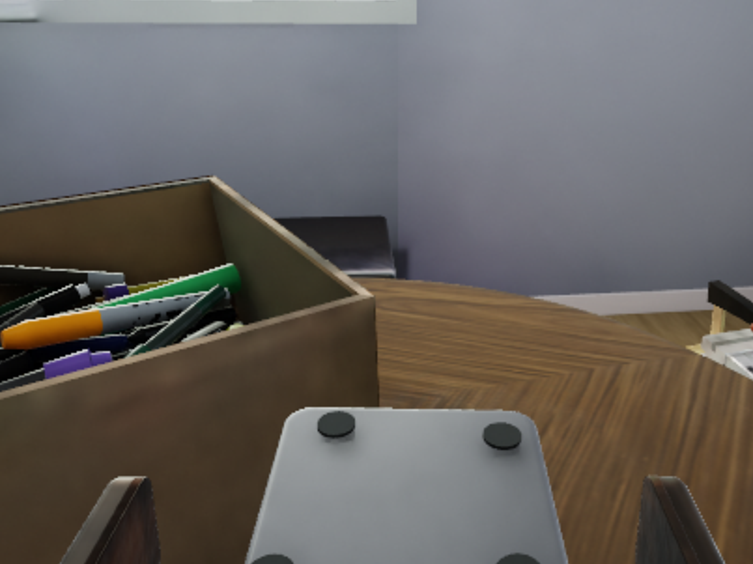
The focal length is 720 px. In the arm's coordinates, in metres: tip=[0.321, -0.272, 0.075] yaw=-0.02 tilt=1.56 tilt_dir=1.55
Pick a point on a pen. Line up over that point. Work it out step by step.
Pen: at (182, 325)
Going straight down, the gripper lands at: (400, 561)
Offset right in the image ~ -0.112 m
Offset up in the image ~ 0.190 m
Image right, in the arm's axes = (cos(yaw), sin(yaw)) = (cos(-0.02), sin(-0.02)) = (1.000, -0.020)
Image up, in the arm's axes = (-sin(yaw), cos(yaw)) = (0.020, 1.000)
Move = offset right * image right + offset up * image up = -0.112 * (1.000, -0.020) + 0.190 * (0.020, 1.000) = (-0.108, 0.192) m
New position = tip + move = (0.321, -0.272) + (-0.108, 0.192) = (0.213, -0.080) m
Length of the move = sqrt((-0.108)**2 + 0.192**2) = 0.220 m
Lined up already (within 0.02 m)? 0.220 >= 0.02, so no
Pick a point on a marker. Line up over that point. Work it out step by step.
Marker: at (70, 329)
Going straight down, the gripper lands at: (400, 561)
Offset right in the image ~ -0.159 m
Offset up in the image ~ 0.176 m
Image right, in the arm's axes = (cos(yaw), sin(yaw)) = (cos(-0.02), sin(-0.02)) = (1.000, -0.020)
Image up, in the arm's axes = (-sin(yaw), cos(yaw)) = (0.020, 1.000)
Move = offset right * image right + offset up * image up = -0.159 * (1.000, -0.020) + 0.176 * (0.020, 1.000) = (-0.155, 0.179) m
New position = tip + move = (0.321, -0.272) + (-0.155, 0.179) = (0.166, -0.093) m
Length of the move = sqrt((-0.155)**2 + 0.179**2) = 0.237 m
Lined up already (within 0.02 m)? 0.237 >= 0.02, so no
